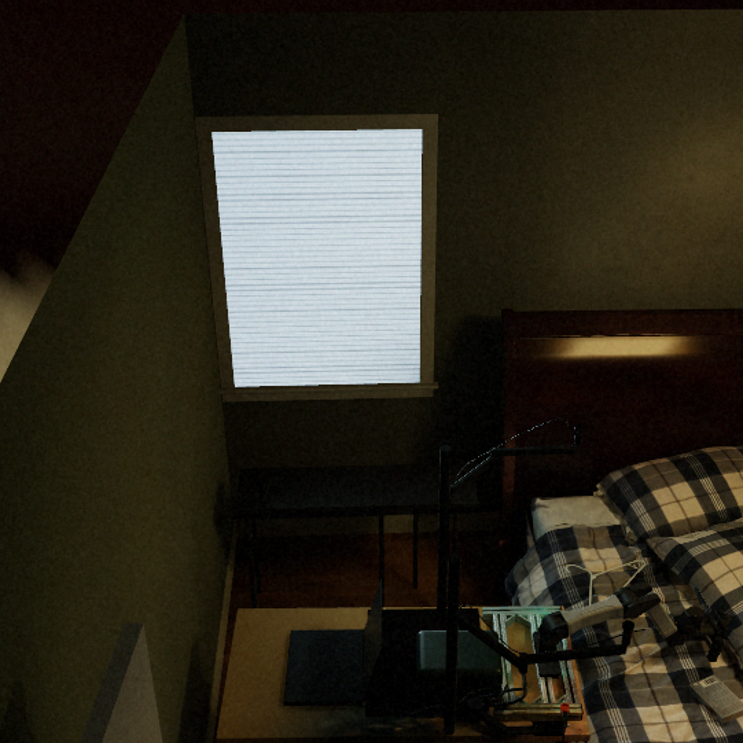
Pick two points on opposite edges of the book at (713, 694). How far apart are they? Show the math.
Physical size: about 17.1 cm
Endpoints: (700, 681), (737, 718)
Apparent size = sqrt((737 - 700)^2 + (718 - 681)^2) = 52 px
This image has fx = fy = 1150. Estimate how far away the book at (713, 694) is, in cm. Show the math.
Depth = focal length * physical size / apparent size = 1150 * 17.1 / 52 = 378.2 cm
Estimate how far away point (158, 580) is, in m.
3.42
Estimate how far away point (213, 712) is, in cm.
450.6
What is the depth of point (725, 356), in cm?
475.8
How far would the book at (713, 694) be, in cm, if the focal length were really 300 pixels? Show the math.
Depth = focal length * physical size / apparent size = 300 * 17.1 / 52 = 98.7 cm
